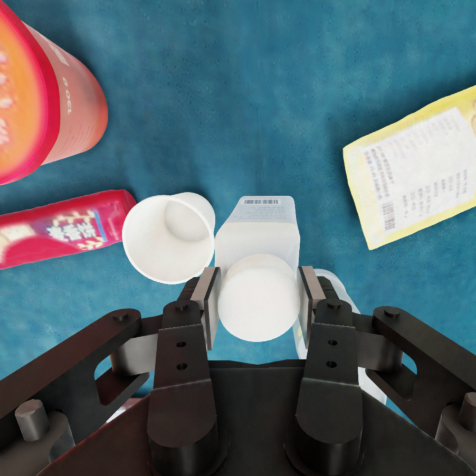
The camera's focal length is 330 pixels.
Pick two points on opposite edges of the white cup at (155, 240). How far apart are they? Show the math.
Physical size ≈ 7.1 cm
Opposite edges: (123, 244), (213, 234)
Apparent size = √((213 − 123)² + (244 − 234)²) = 91 px
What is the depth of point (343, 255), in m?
0.360
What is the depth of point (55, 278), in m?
0.358
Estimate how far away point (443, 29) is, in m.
0.286
